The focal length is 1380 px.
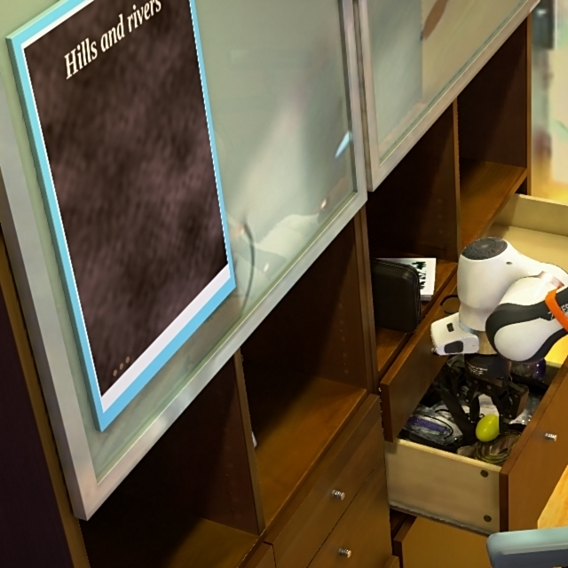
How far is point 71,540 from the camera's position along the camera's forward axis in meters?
1.490

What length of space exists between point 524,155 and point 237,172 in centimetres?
115.1

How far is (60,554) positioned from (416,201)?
1.092m

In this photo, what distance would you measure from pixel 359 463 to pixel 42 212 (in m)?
0.969

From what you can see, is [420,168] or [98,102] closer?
[98,102]

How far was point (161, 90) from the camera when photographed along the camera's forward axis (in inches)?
56.40

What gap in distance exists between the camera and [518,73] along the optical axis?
255.8 cm

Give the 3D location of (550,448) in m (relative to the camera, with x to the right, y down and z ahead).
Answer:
(0.454, 0.280, 2.357)

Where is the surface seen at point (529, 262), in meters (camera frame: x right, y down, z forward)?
(0.370, -0.033, 2.084)

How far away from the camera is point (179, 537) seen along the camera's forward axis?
1926mm

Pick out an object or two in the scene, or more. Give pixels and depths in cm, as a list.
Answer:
- closed drawer [320, 492]: 203.0 cm
- yellow green egg-shaped toy [483, 430]: 227.9 cm

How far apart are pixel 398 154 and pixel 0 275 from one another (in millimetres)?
880

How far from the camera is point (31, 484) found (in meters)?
1.456

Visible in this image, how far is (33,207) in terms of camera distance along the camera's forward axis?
1.294 meters

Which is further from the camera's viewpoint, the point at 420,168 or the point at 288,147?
the point at 420,168

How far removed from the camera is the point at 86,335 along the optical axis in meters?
1.398

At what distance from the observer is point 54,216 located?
51.60 inches

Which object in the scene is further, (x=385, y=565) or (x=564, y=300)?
(x=385, y=565)
